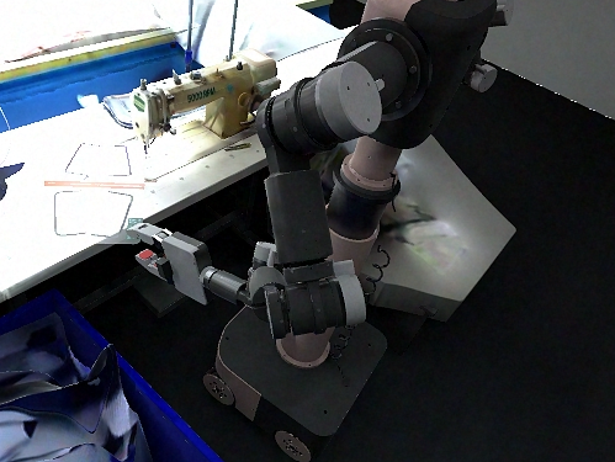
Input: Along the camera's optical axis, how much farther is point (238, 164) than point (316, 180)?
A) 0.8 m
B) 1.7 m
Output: A) 0.8 m
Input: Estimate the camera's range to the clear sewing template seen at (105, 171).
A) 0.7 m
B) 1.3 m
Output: B) 1.3 m
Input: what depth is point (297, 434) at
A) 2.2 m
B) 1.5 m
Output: B) 1.5 m
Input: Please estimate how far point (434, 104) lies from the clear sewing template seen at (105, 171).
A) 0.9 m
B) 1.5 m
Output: A) 0.9 m
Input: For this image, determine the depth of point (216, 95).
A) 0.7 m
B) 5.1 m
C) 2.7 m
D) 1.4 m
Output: D) 1.4 m
